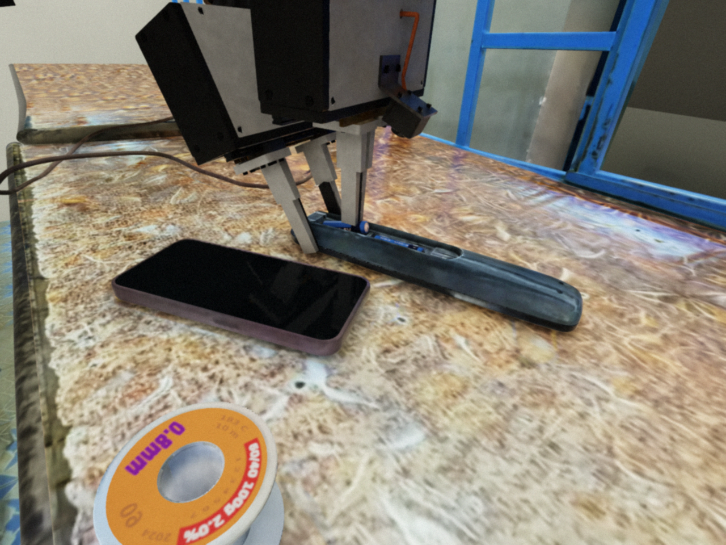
What depth would a depth sensor at the camera report for the dark remote control at pixel (498, 283) in cm? No need to be exact. -> 26 centimeters
The black phone at pixel (308, 324) is how far from the camera in cm? No need to be exact. -> 22 centimeters
What depth would a depth sensor at the camera report for the brown power cord at pixel (67, 156) in cm? No need to be exact. -> 36 centimeters
The surface at (478, 291) is how far from the camera in cm? No need to be exact. -> 26 centimeters
I want to know how far the surface at (387, 368) is from the camera. Give it in cm. No need to be exact. -> 22 centimeters
What's the depth of the surface at (98, 66) in this frame in cm? No need to be exact. -> 156 centimeters
camera to the surface at (115, 227) distance pls
Give it in cm. No need to be exact. -> 33 centimeters
